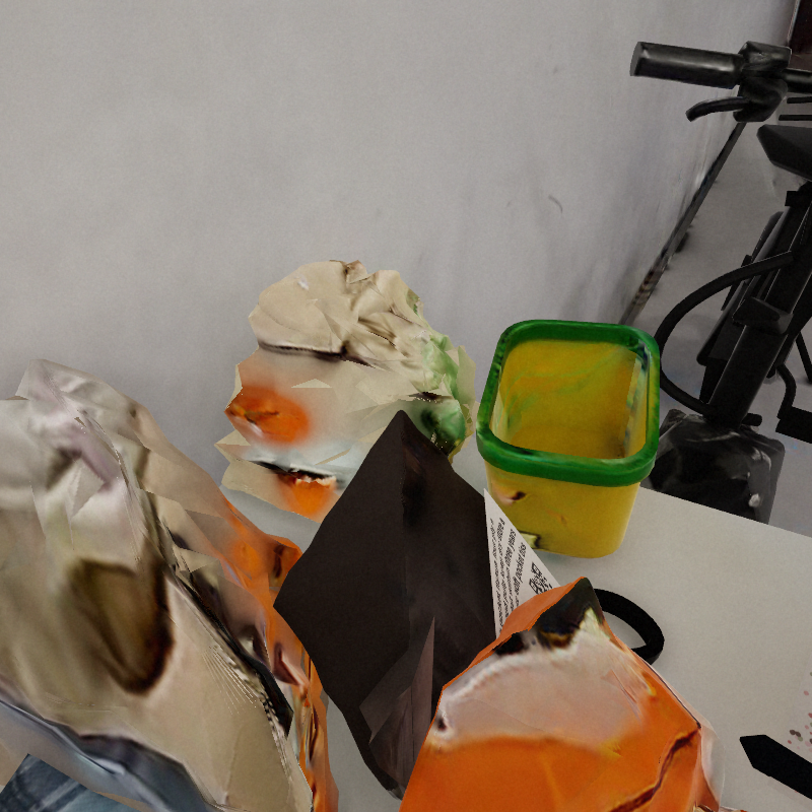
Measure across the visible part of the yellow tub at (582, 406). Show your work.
Physical size ≈ 15.0 cm
Opposite edges: (559, 554), (574, 320)
Size in pixels = √((574 - 559)² + (554 - 320)²) = 234 px
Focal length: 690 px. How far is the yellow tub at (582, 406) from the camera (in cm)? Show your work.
Distance from the camera = focal length · physical size / size in pixels = 690 · 15.0 / 234 = 44.2 cm
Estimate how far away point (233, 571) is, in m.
0.34
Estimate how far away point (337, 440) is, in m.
0.43
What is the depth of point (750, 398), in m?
0.92
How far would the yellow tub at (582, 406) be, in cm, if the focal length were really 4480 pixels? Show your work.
Distance from the camera = focal length · physical size / size in pixels = 4480 · 15.0 / 234 = 287.2 cm
